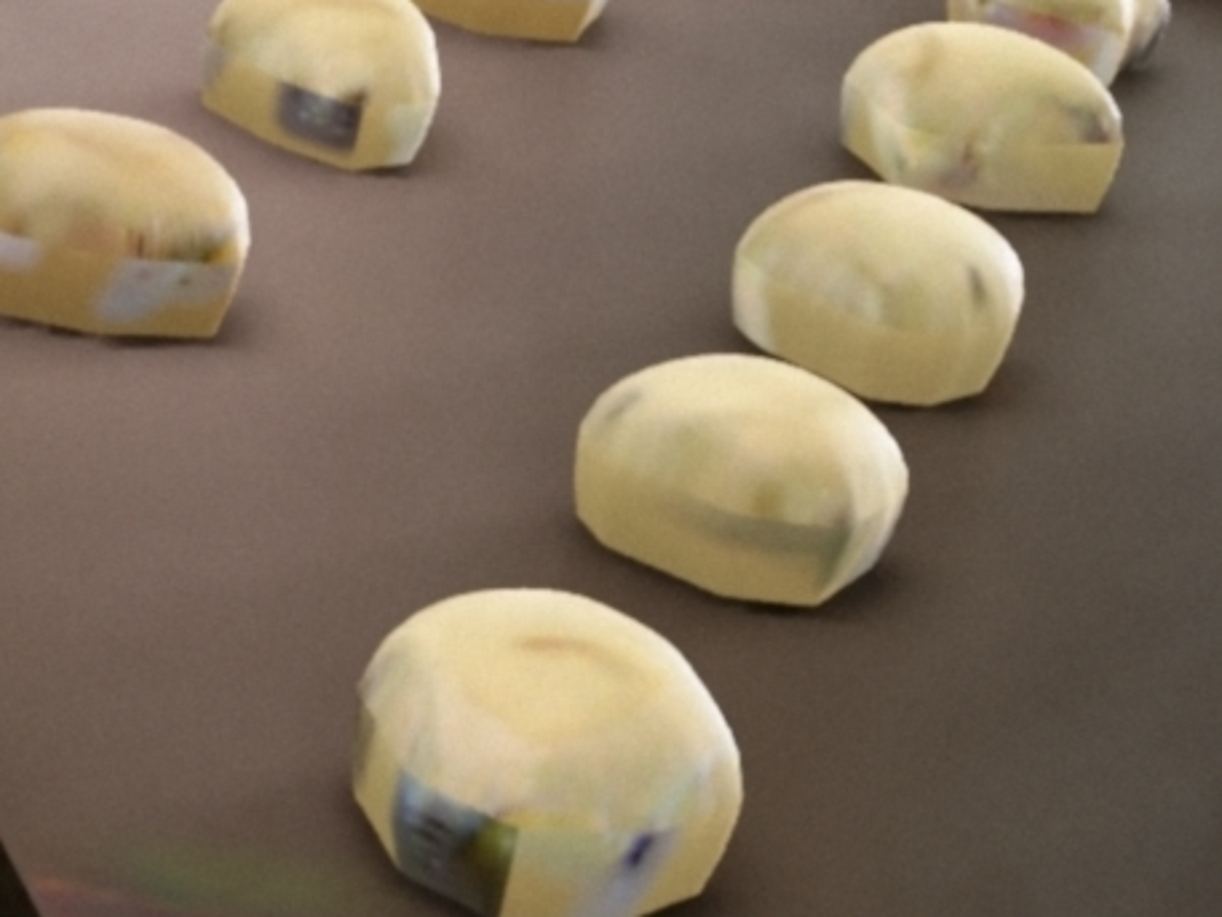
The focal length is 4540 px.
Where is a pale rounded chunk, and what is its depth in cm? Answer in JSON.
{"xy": [798, 522], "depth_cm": 57.8}
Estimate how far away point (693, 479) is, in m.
0.581
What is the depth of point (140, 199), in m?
0.630
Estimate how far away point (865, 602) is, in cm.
58.9
